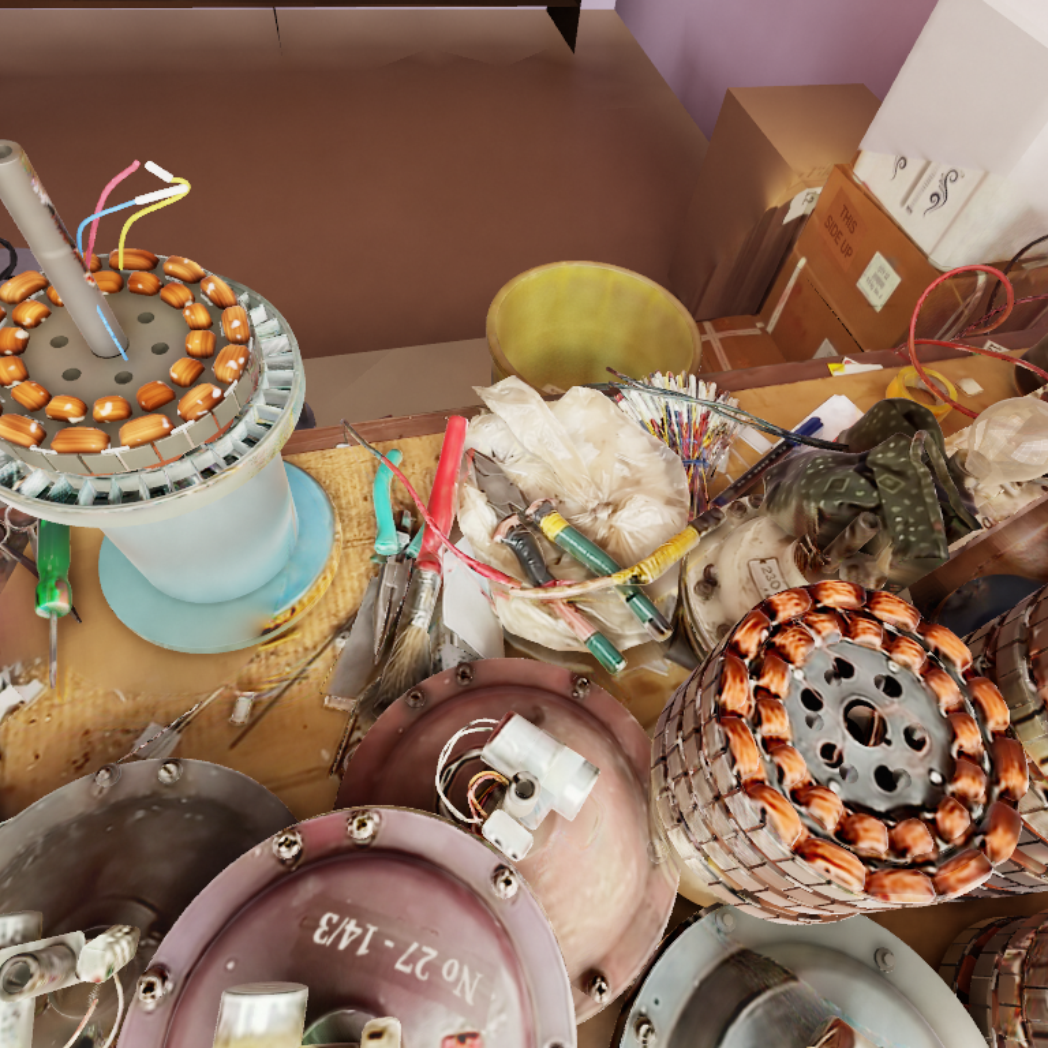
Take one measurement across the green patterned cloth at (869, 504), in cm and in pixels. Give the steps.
True size ≈ 9.0 cm
Edges: (837, 451), (916, 581)
Apparent size = sqrt((916 - 837)^2 + (581 - 451)^2) = 152 px
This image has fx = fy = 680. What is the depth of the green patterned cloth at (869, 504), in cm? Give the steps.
Depth = focal length * true size / apparent size = 680 * 9.0 / 152 = 40.3 cm
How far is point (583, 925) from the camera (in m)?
0.322
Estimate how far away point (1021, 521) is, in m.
0.560
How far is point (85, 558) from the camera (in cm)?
45.2
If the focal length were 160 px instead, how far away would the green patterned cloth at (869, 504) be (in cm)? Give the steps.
Depth = focal length * true size / apparent size = 160 * 9.0 / 152 = 9.5 cm
